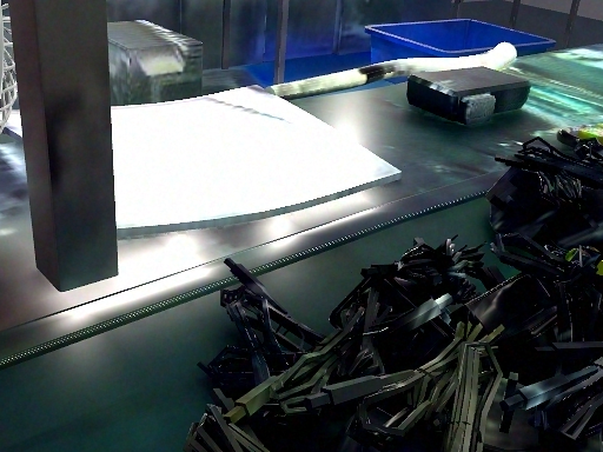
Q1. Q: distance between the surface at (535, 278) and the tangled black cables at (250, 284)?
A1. 0.170 m

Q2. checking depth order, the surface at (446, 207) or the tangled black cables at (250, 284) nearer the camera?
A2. the tangled black cables at (250, 284)

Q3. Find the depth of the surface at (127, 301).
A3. 0.433 m

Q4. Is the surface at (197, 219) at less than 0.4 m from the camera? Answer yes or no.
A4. no

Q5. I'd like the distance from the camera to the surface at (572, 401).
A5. 0.314 m

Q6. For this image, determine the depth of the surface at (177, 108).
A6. 0.767 m

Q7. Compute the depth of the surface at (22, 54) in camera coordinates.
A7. 0.391 m

